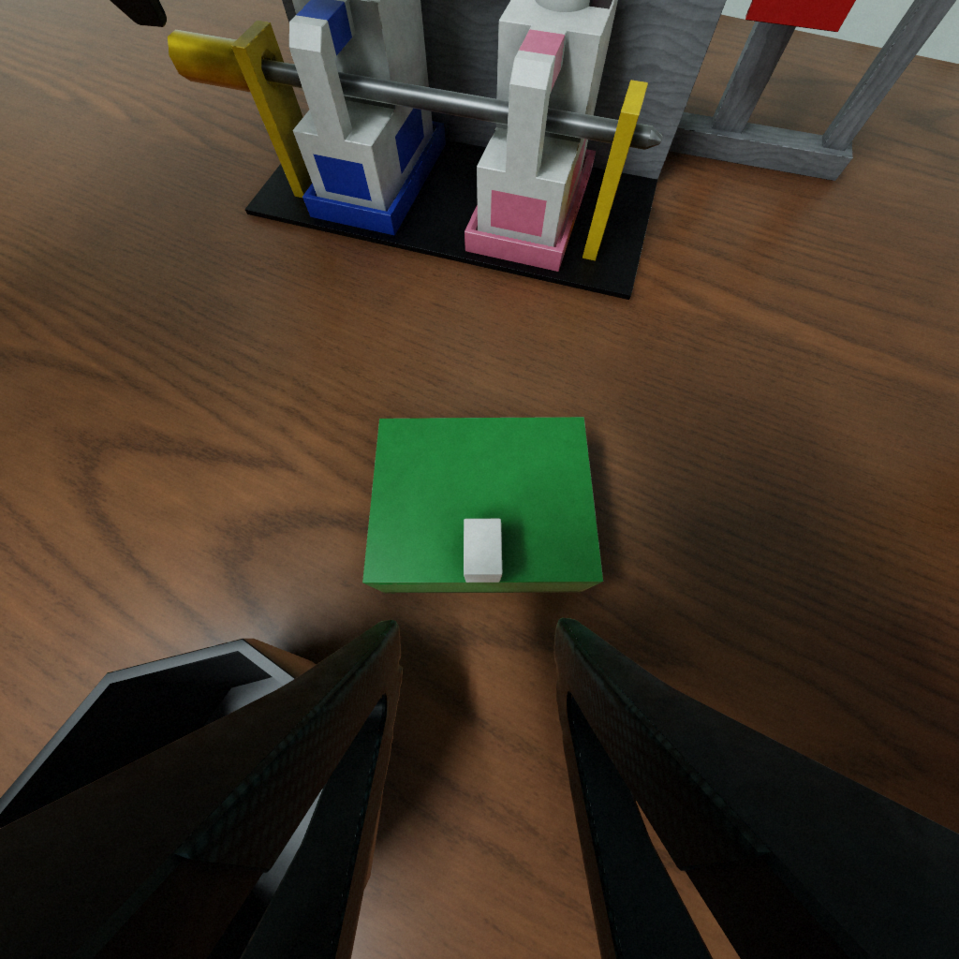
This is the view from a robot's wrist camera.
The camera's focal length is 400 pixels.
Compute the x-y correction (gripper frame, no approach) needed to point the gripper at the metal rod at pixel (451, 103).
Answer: left: 1.3 cm / up: 18.1 cm
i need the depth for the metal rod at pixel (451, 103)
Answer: 19.7 cm
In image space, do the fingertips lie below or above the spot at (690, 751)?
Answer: above
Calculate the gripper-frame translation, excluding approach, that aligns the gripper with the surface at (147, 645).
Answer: left: 13.6 cm / down: 5.3 cm
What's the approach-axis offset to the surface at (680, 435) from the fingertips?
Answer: 12.4 cm
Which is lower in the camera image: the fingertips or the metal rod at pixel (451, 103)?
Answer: the fingertips
